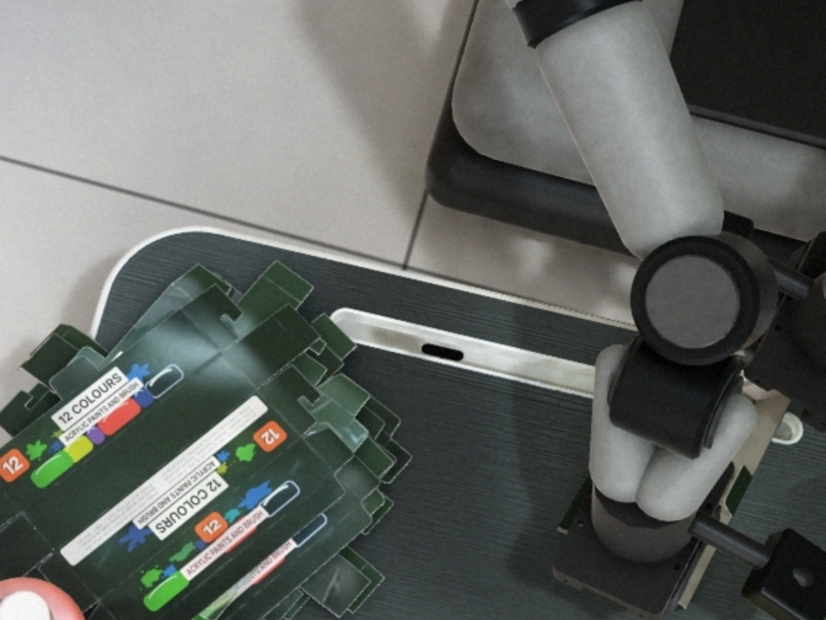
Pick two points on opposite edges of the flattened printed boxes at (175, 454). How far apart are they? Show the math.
Real size ≈ 22.8 cm
Opposite edges: (38, 568), (319, 335)
Size in pixels = √((319 - 38)² + (568 - 335)²) = 365 px
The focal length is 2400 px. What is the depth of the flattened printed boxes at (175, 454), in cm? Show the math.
Distance = focal length · real size / size in pixels = 2400 · 22.8 / 365 = 149.9 cm
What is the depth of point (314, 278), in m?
1.524
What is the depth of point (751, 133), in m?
1.628
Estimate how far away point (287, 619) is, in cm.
142.9
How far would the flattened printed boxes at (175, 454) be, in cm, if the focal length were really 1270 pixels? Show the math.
Distance = focal length · real size / size in pixels = 1270 · 22.8 / 365 = 79.3 cm
